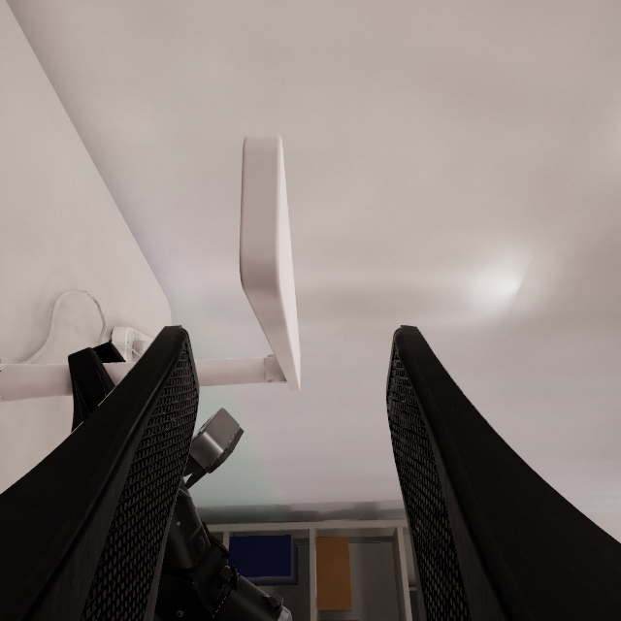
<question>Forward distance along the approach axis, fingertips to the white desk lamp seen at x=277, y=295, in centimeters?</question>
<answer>0.6 cm or so.</answer>
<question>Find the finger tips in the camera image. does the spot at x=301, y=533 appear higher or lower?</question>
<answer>The spot at x=301, y=533 is lower in the camera image.</answer>
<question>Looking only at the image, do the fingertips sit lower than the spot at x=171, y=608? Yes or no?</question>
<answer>No.</answer>
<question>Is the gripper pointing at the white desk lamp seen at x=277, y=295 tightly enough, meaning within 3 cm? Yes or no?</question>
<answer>yes</answer>
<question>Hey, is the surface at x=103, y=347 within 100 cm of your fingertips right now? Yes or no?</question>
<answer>yes</answer>
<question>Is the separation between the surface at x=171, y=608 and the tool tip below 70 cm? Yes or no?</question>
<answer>yes</answer>
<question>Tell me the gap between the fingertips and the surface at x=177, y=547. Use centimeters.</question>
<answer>About 39.0 cm.</answer>
